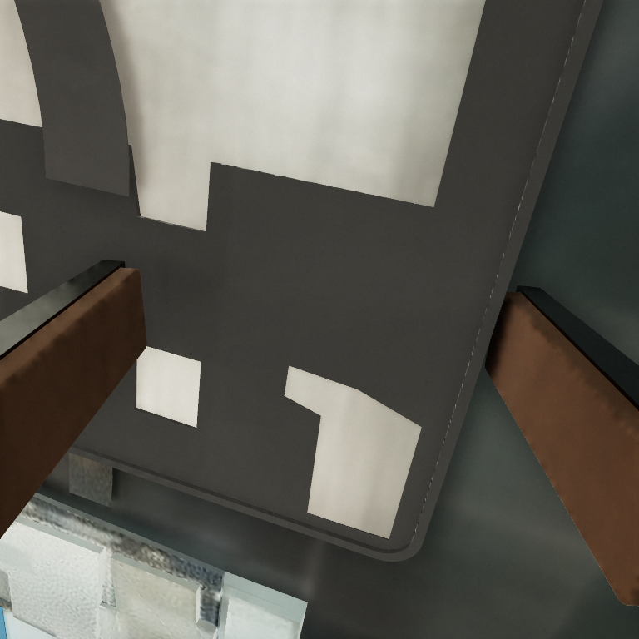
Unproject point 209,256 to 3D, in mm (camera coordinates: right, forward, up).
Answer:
(-20, 89, 12)

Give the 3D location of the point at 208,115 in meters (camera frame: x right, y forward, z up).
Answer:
(-0.019, 0.081, 0.034)

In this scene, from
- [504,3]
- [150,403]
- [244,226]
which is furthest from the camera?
[150,403]

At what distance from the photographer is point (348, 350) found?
3.47 inches

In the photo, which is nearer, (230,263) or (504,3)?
(504,3)

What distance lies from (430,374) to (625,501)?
0.04 meters

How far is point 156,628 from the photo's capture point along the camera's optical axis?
136mm

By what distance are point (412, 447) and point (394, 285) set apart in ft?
0.10

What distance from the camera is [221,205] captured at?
0.279 ft

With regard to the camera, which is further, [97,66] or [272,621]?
[272,621]

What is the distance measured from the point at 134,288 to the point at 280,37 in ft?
0.15

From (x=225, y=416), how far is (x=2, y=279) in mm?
57

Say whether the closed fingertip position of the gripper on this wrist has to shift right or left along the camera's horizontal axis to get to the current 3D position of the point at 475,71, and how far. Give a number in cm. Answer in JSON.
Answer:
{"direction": "right", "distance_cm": 2.2}

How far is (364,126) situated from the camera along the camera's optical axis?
2.93 inches

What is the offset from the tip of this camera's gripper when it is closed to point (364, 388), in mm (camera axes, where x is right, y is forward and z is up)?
(8, 5, -13)

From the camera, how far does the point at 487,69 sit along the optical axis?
0.220 feet

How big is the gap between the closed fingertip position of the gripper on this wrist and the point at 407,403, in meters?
0.02

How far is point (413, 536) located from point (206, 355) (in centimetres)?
5.6

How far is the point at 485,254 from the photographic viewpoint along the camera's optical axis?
0.249 feet

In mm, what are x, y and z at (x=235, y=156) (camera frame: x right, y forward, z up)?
(-14, 82, 28)

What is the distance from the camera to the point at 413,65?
7.0 cm

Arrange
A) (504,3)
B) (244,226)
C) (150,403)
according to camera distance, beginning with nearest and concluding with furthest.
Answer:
(504,3)
(244,226)
(150,403)

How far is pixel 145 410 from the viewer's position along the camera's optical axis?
108mm

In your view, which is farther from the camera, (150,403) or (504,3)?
(150,403)

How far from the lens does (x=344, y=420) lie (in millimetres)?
94

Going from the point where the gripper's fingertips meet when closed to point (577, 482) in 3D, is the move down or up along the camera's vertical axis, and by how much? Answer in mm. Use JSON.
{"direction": "down", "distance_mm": 19}
